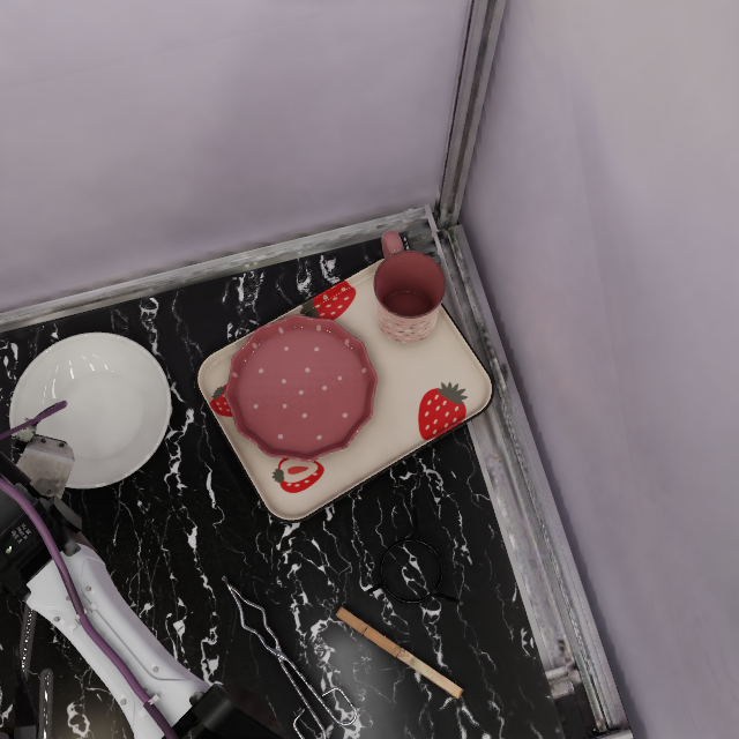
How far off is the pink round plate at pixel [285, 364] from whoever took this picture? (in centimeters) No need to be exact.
~115 cm.

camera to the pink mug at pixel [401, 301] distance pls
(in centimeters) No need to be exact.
~118 cm.

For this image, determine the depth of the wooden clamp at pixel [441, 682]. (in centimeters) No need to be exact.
~104 cm.

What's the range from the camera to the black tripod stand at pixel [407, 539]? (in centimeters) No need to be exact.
~109 cm.

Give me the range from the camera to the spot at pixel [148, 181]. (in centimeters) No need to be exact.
~103 cm.

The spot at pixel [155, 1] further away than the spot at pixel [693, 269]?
Yes.

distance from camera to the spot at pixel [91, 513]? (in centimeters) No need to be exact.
~111 cm.

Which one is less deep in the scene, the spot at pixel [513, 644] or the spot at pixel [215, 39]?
The spot at pixel [215, 39].

